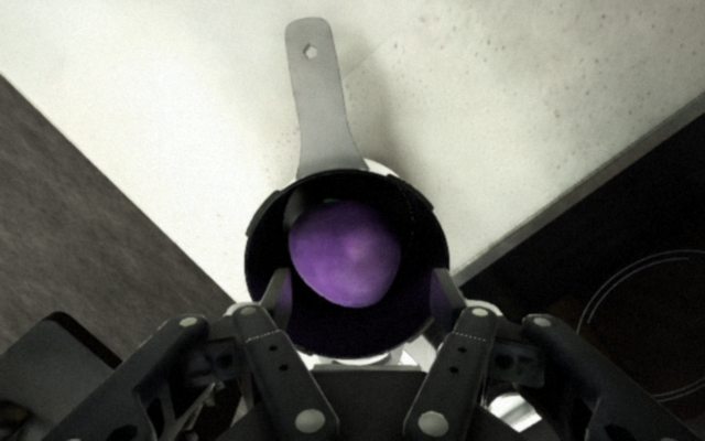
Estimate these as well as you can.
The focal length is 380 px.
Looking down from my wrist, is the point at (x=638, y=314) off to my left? no
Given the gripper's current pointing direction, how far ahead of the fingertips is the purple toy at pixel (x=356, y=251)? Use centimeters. Something like 4.7 cm.
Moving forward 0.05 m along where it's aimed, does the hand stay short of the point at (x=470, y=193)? yes
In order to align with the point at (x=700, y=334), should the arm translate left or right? It's right for the point at (x=700, y=334).
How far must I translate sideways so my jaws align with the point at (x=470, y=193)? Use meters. Looks like 0.083 m right.
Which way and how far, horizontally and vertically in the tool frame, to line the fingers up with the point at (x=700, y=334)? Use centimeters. Move the gripper 28.0 cm right and 9.8 cm down.
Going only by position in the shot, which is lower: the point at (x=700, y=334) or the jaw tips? The point at (x=700, y=334) is lower in the shot.
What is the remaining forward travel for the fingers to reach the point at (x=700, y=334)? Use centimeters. 10.3 cm or so.
